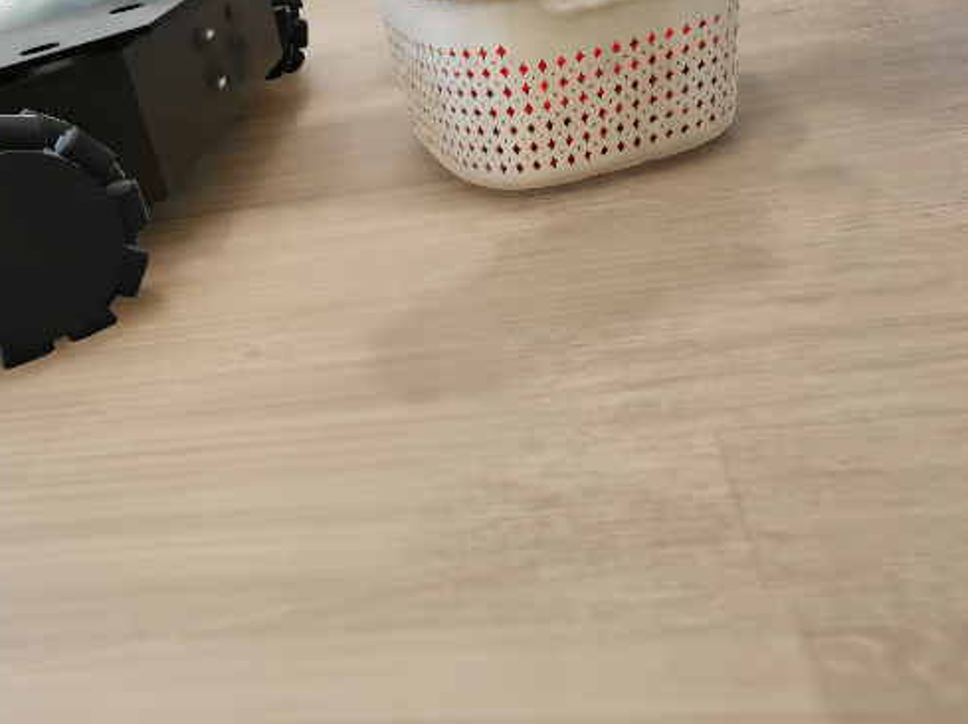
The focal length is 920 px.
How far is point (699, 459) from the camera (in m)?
0.355
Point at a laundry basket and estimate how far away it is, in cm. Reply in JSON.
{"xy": [444, 0], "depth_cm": 56.1}
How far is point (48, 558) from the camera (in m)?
0.383
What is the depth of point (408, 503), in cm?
36.8
